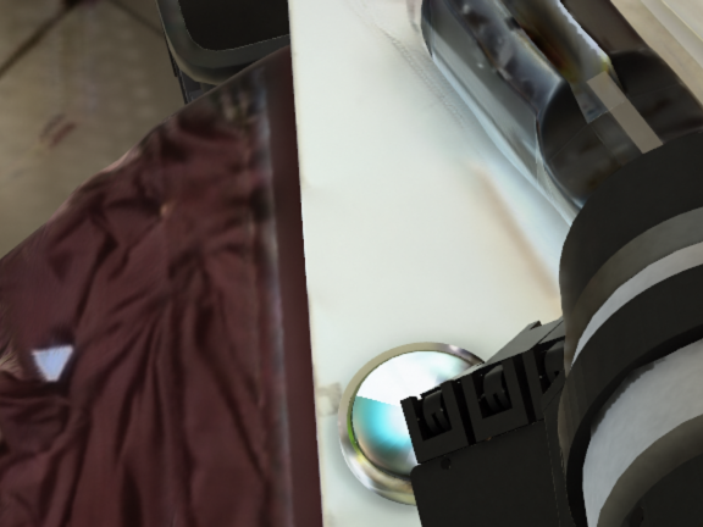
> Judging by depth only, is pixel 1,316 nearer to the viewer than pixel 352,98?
No
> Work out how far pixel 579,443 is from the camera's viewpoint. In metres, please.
1.19 m
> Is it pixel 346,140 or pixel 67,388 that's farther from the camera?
Pixel 67,388
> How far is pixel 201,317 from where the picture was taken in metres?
2.40 m
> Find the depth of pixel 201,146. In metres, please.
2.47 m
